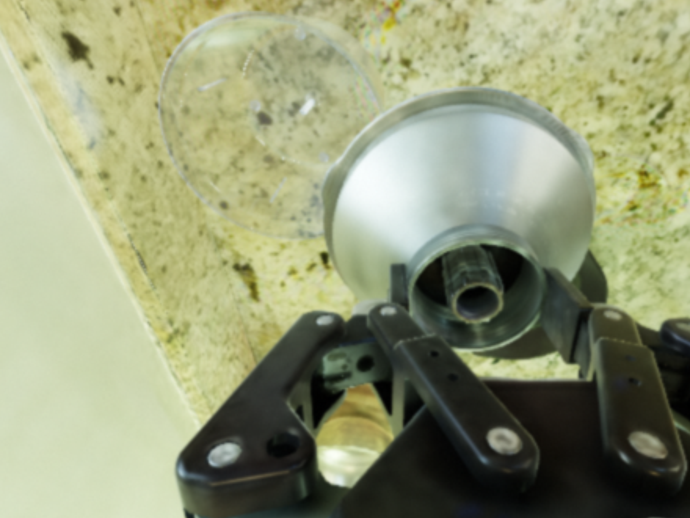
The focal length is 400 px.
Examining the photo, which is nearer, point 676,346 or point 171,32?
point 676,346

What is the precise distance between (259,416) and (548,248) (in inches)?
5.03

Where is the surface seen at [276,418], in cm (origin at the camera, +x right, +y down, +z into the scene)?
(-1.3, 3.1, 8.2)

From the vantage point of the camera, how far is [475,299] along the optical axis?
165mm

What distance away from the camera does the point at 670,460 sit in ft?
0.198

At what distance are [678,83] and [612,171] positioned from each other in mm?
79

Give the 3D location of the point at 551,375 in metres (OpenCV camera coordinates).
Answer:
(0.262, 0.148, 0.479)

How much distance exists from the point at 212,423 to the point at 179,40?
0.328 m

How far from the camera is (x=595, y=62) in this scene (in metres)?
0.279

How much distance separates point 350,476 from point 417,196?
42.7 centimetres

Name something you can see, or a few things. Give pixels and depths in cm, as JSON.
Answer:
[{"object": "transparent container", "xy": [245, 146], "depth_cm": 33.2}]

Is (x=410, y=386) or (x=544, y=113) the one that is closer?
(x=410, y=386)

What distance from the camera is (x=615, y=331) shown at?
10.2 cm

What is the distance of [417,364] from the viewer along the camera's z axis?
0.088 m

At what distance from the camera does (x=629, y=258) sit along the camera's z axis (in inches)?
14.50

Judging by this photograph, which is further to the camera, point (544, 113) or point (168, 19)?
point (168, 19)

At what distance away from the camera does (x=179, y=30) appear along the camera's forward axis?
32.0 cm

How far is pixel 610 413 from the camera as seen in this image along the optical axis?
0.234ft
